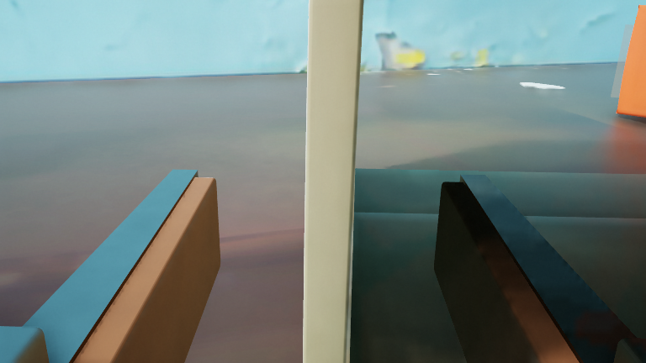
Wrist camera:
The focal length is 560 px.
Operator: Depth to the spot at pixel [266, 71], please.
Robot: Looks like 46.3 cm.
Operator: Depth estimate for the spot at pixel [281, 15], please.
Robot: It's 45.1 cm away.
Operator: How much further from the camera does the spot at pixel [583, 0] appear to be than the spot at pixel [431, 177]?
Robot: Depth difference is 29.3 cm.
